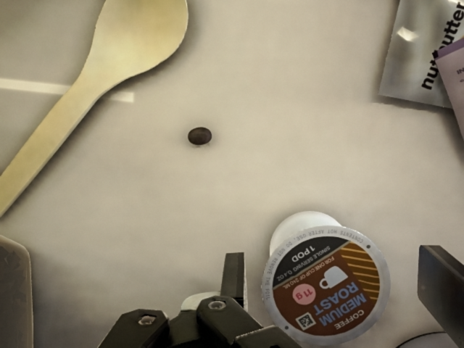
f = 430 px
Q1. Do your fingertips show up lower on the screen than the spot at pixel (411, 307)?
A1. Nope.

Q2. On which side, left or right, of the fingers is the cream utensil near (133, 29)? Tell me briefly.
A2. I'm going with left.

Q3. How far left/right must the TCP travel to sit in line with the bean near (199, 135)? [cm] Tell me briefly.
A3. Just about 5.3 centimetres to the left.

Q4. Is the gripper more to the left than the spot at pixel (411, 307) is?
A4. Yep.

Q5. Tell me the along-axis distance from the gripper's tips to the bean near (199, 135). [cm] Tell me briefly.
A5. Looks like 3.9 centimetres.

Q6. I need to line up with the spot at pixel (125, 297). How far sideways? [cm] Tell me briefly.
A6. Around 9.3 centimetres to the left.

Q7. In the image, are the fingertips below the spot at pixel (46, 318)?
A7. Nope.

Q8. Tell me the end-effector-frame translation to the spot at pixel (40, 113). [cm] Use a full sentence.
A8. Move 12.9 centimetres to the left, 5.7 centimetres up and 4.5 centimetres forward.

